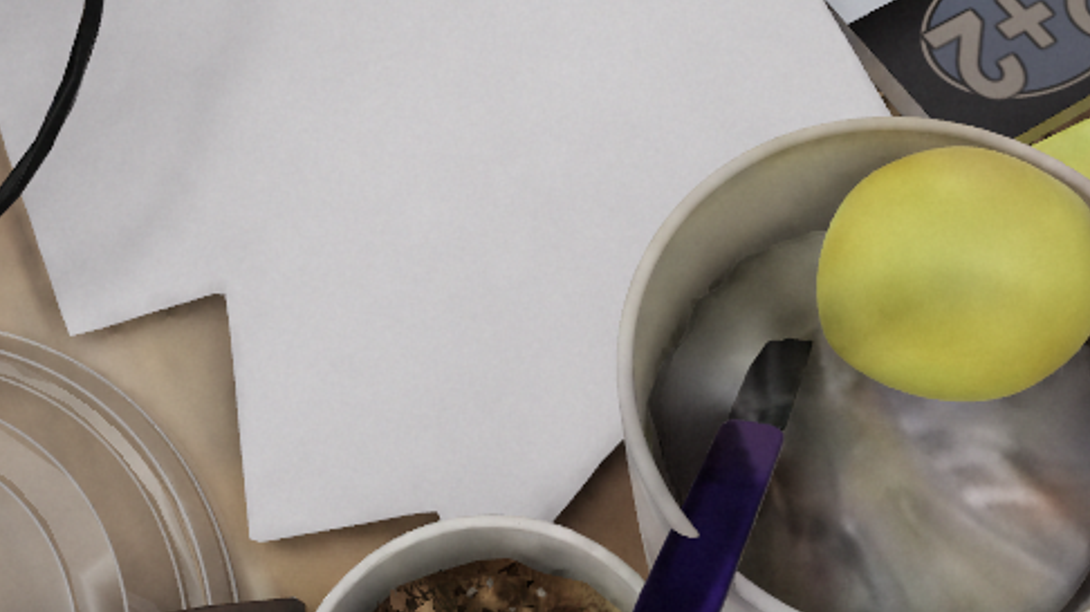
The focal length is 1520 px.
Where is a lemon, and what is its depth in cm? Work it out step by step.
Pixel: (943, 245)
Endpoints: (961, 146), (961, 401)
Size in pixels = 401 - 146 = 255 px
Physical size: about 4.4 cm
Distance = focal length * physical size / size in pixels = 1520 * 4.4 / 255 = 26.2 cm
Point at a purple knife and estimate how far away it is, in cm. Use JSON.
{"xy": [687, 581], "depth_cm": 22.8}
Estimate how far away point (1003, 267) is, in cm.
24.4
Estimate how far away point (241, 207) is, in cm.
38.6
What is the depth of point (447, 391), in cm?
36.1
